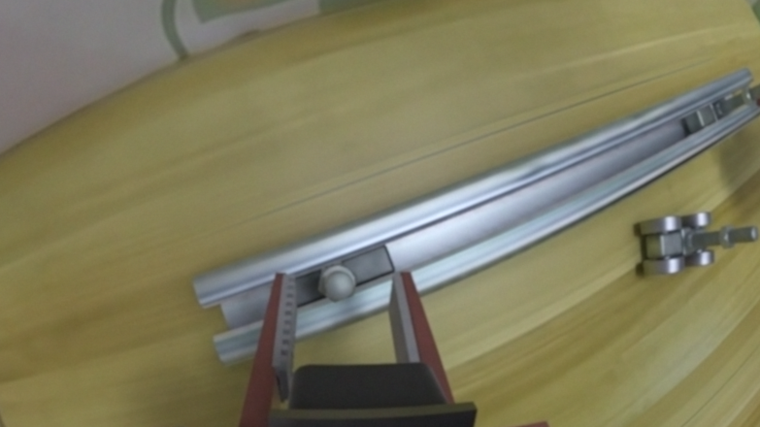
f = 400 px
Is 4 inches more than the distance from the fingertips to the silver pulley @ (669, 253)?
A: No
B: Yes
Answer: A: No
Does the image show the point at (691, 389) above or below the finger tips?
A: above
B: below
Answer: B: below
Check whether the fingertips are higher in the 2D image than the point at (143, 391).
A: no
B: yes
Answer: B: yes
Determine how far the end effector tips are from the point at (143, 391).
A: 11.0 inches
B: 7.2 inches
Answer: B: 7.2 inches
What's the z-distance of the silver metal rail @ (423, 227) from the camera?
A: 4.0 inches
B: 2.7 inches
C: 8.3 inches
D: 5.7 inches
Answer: C: 8.3 inches
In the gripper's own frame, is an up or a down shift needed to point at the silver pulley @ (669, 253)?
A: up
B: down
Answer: B: down
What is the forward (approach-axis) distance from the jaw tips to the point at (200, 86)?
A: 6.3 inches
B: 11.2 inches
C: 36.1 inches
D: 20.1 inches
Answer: A: 6.3 inches
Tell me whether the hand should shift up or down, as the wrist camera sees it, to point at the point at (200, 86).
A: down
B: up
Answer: B: up
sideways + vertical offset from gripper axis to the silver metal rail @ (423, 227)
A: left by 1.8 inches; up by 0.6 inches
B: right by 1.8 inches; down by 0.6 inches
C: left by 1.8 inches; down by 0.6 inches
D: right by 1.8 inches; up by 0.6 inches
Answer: B: right by 1.8 inches; down by 0.6 inches
